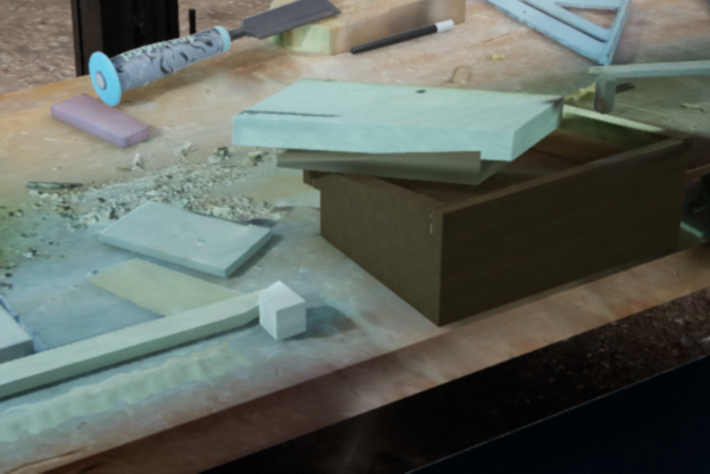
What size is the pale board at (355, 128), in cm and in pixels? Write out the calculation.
Actual size ≈ 23.4 cm
Edge pixels: (232, 120), (538, 141)
Size in pixels = √((538 - 232)² + (141 - 120)²) = 307 px
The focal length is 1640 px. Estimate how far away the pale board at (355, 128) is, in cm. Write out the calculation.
Depth = focal length × actual size / size in pixels = 1640 × 23.4 / 307 = 125.0 cm
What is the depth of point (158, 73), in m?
1.506
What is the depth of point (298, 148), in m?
1.239
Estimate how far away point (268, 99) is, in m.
1.281
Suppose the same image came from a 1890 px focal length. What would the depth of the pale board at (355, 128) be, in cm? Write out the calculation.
Depth = focal length × actual size / size in pixels = 1890 × 23.4 / 307 = 144.1 cm
